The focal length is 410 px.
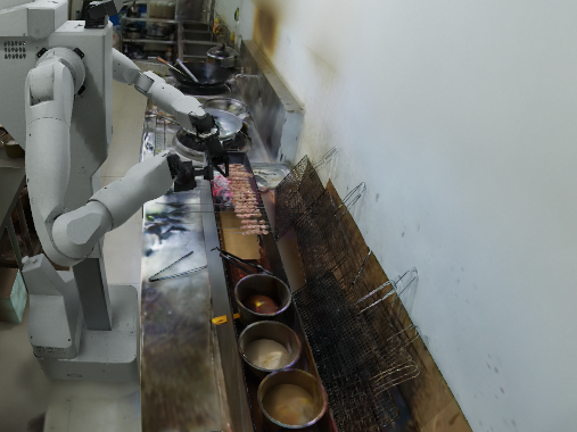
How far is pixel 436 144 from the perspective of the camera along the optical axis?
1.074 metres

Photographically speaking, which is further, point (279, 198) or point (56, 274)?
point (279, 198)

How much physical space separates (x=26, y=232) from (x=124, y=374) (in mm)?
962

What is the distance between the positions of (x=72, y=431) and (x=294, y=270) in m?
1.297

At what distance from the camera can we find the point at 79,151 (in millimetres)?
1177

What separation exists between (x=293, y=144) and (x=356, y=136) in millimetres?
690

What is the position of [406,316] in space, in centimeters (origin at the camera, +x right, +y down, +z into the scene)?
(37.2, 32.4, 122.7)

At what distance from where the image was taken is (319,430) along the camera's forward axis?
0.933m

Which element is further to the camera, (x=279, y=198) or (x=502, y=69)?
(x=279, y=198)

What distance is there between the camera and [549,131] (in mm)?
703

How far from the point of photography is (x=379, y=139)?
4.496 feet

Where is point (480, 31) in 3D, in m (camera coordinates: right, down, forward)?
(0.483, -0.429, 0.846)

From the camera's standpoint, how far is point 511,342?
2.680ft

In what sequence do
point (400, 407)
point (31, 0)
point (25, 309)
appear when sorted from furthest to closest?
point (25, 309) → point (400, 407) → point (31, 0)

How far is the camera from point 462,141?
3.178ft

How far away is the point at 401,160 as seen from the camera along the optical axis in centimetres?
125.1

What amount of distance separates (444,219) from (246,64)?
2350 millimetres

